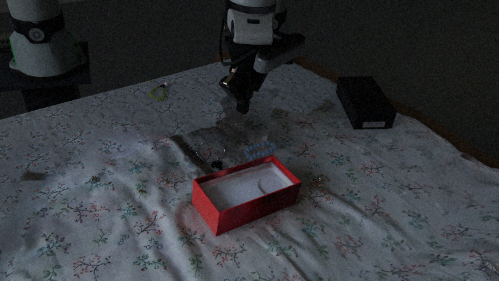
how wide the red open gift box at (271, 182) is? In centimeters, please. A rough figure will do. Digits only.

11

Actual length of the red open gift box at (271, 182), please. In centimeters, please. A rough figure will do. Digits only.

19

Find the depth of the light blue bead bracelet at (262, 153). In centimeters, please. A rough figure will do. Digits only.

87

